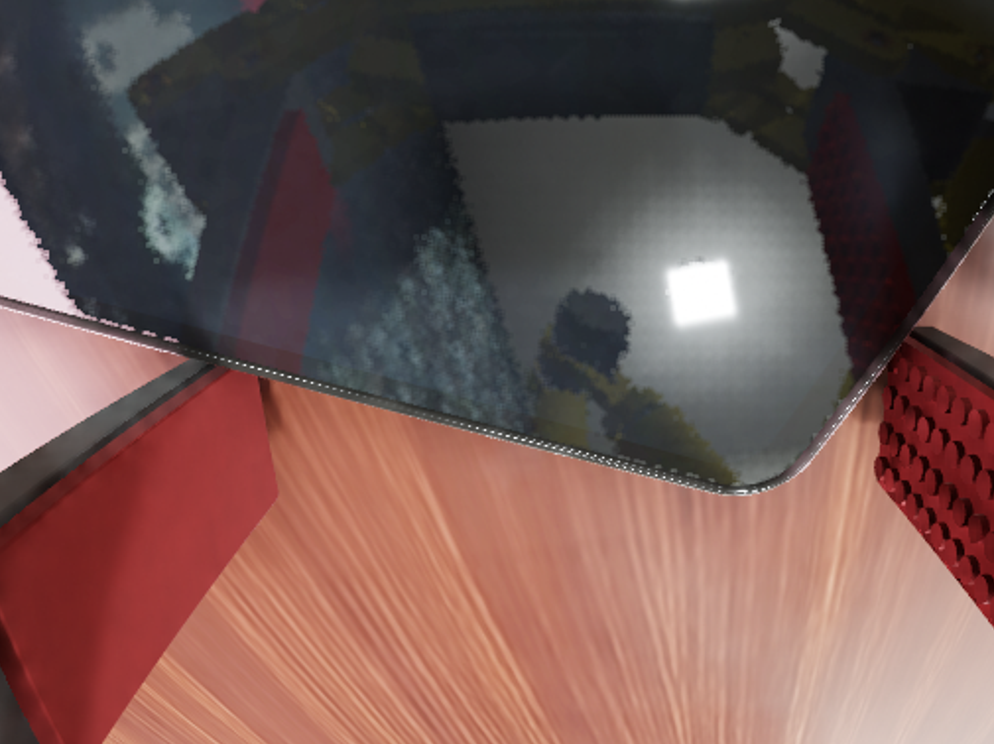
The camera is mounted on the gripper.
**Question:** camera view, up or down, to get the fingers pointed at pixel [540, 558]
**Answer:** Down

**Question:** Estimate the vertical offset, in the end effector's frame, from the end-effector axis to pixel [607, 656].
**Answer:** Down: 2.7 in

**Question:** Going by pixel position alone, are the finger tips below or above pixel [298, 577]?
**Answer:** Above

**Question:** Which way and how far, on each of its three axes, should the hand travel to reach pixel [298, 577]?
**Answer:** Left: 2.1 in, then down: 1.7 in, then forward: 0.5 in

